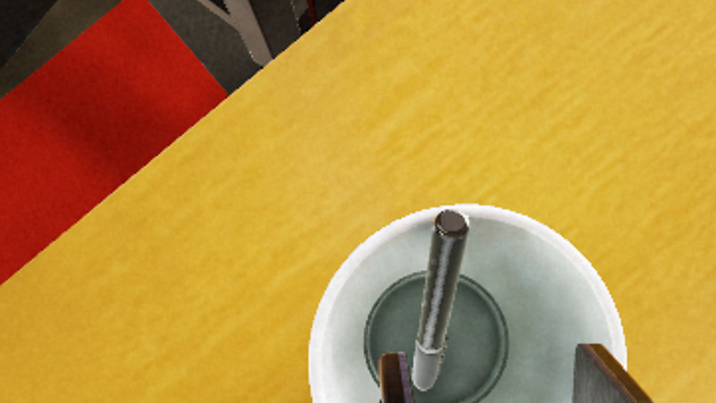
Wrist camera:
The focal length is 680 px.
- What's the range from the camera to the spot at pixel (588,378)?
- 6 inches or so.
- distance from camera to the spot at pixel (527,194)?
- The depth is 13 inches.
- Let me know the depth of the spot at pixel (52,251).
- It's roughly 13 inches from the lens.
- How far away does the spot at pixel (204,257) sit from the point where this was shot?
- 13 inches.
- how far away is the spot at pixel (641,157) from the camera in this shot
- That's 13 inches.
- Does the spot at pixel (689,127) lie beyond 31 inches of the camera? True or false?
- false
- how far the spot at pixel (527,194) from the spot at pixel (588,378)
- 7 inches or so.
